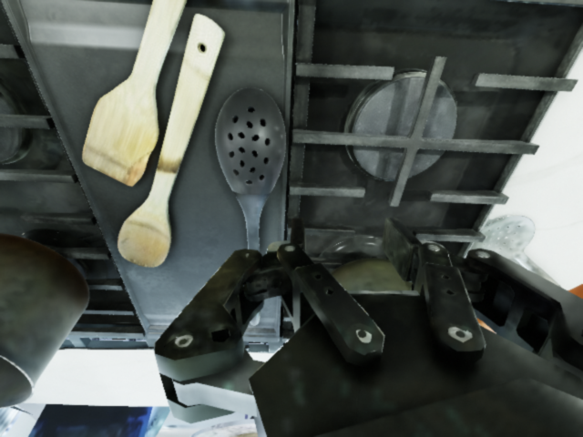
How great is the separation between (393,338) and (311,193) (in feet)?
0.759

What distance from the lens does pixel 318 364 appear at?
0.226 ft

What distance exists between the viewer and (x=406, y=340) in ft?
0.247

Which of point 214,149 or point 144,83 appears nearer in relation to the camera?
point 144,83

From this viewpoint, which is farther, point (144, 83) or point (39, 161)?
point (39, 161)

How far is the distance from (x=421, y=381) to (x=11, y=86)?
0.432 metres

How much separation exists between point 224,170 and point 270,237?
115 mm

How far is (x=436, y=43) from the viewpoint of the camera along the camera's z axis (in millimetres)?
264

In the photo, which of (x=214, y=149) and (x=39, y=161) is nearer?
(x=214, y=149)

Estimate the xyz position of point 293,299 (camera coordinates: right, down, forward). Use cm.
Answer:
(0.1, 3.2, 10.5)

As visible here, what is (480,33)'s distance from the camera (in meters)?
0.259

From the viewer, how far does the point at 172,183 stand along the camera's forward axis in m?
0.291

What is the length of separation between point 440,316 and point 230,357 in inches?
2.38

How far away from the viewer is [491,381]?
2.50 inches

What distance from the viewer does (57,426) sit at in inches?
36.89

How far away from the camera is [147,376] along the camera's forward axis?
605 millimetres

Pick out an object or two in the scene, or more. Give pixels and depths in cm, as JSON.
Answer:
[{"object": "wooden flat spatula", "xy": [127, 135], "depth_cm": 25.9}, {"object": "wooden spoon", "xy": [147, 244], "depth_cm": 33.9}, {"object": "stove grate", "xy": [555, 87], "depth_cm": 23.6}, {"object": "dark slotted spoon", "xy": [243, 189], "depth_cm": 26.4}]

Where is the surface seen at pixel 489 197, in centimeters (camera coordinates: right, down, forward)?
(22.7, -2.5, 30.0)
